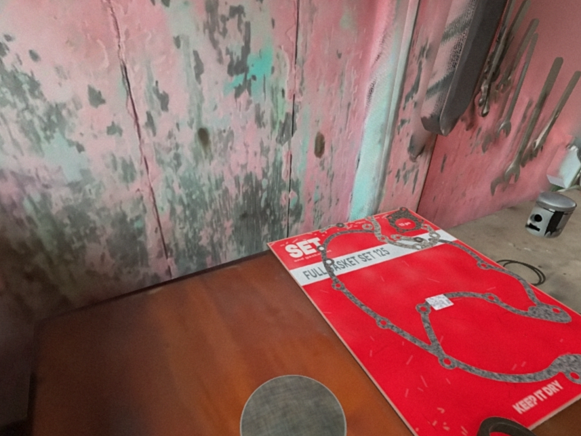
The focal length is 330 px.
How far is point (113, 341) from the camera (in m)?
0.30
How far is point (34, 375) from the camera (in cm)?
27.4
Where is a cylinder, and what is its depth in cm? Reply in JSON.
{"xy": [279, 416], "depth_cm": 17.3}
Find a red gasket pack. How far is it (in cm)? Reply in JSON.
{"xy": [433, 368], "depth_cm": 27.7}
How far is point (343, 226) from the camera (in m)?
0.46
